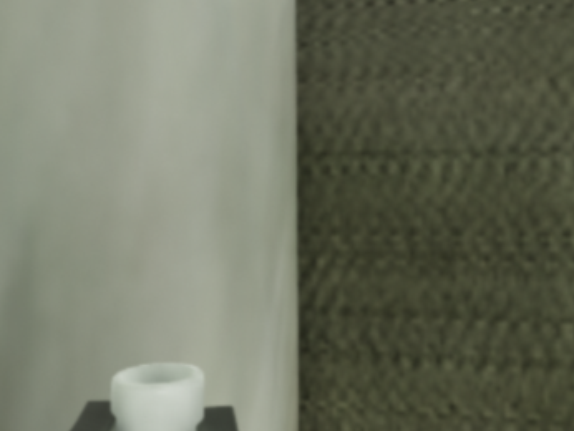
1. how much further is the spot at (556, 171) than the spot at (62, 345) from the cam
Report lengths in centimeters.
78.6 centimeters
2. how much further is the spot at (573, 57) than the spot at (102, 145) from the cam
Report lengths in centimeters.
75.2 centimeters
3. how much further is the spot at (463, 153) than the spot at (87, 40) from the cam
Report lengths in centimeters.
78.0 centimeters
4. Is the spot at (80, 196) more than 9 centimeters from where the picture was taken? Return a boolean.
True
5. how far the spot at (573, 57) from the spot at (102, 145)
Report lengths in centimeters.
89.9 centimeters
